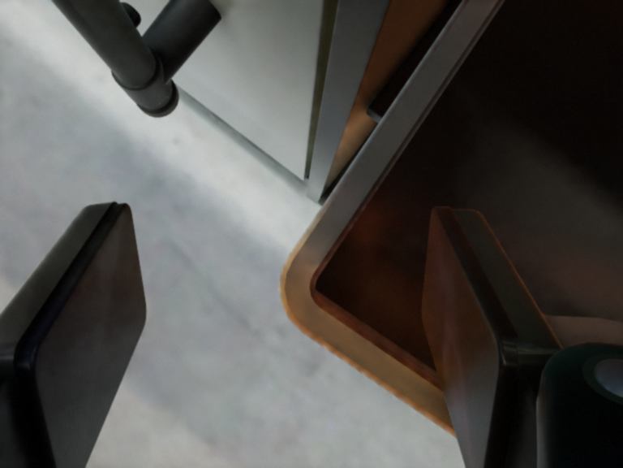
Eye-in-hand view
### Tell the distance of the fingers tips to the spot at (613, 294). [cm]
about 17.1 cm

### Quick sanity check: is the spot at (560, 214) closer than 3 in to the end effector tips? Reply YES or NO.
NO

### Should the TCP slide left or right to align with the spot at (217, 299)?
left

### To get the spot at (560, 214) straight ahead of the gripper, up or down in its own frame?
down

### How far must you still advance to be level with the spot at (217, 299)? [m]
about 0.279 m

